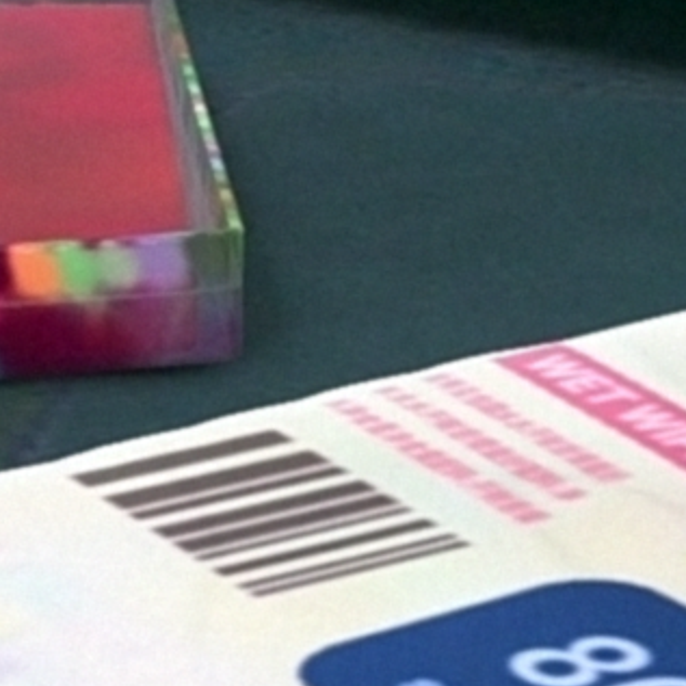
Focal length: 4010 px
Question: distance camera pixel (334, 33)
Answer: 62.8 centimetres, roughly.

Question: Give me the range from the camera to pixel (516, 425).
Answer: Approximately 38.0 centimetres.

Question: Who's farther from the camera here, pixel (652, 120) or pixel (594, 386)?
Answer: Pixel (652, 120) is farther.

Question: How far away does pixel (156, 451) sit from the point where this was shot?
Answer: 37.3 centimetres from the camera.

Question: Is pixel (87, 423) farther from the camera than pixel (87, 509), or is it the other way around?
Answer: Pixel (87, 423) is farther.

Question: Kindly provide the distance between pixel (87, 423) and pixel (594, 386).
Answer: Around 11.2 centimetres.

